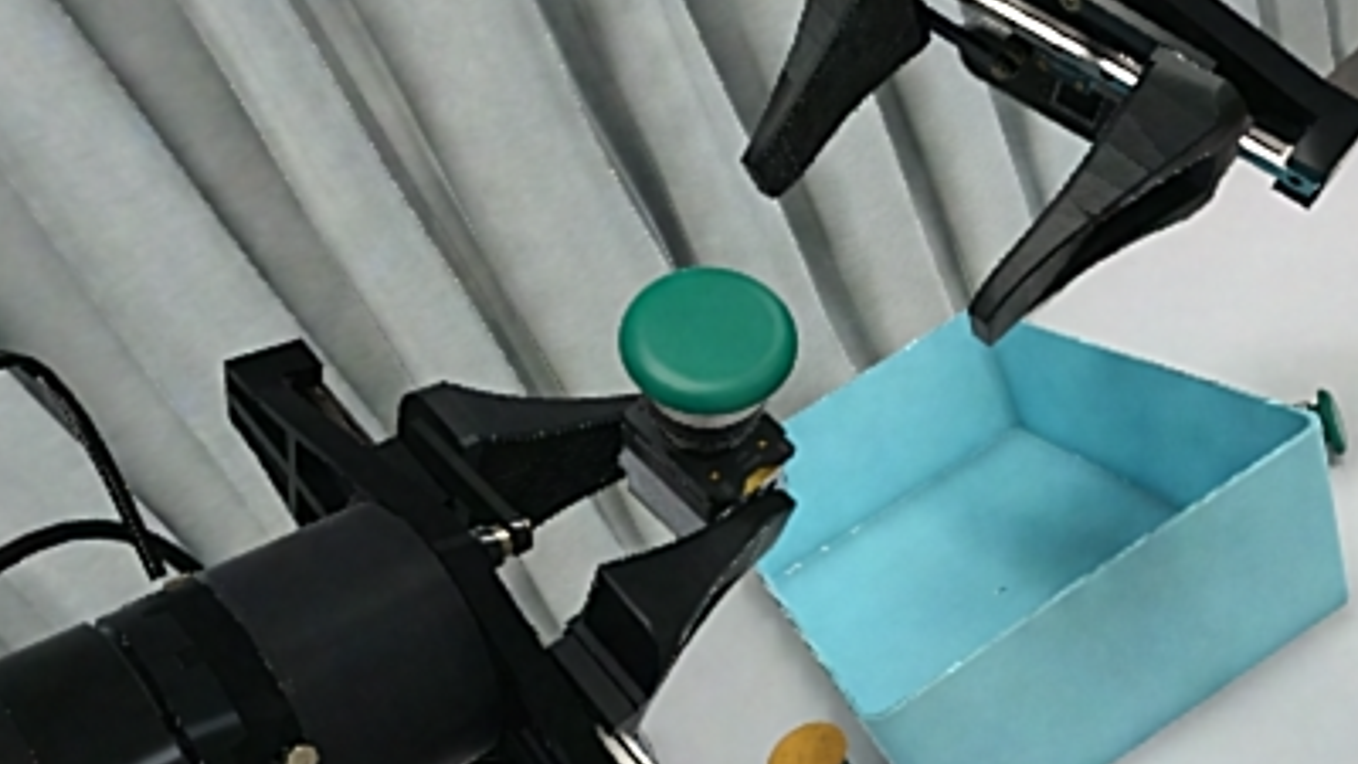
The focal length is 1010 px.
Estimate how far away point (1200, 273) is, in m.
0.819
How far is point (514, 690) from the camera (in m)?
0.191
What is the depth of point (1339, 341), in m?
0.646
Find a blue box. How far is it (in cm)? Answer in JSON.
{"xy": [1159, 514], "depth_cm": 57.6}
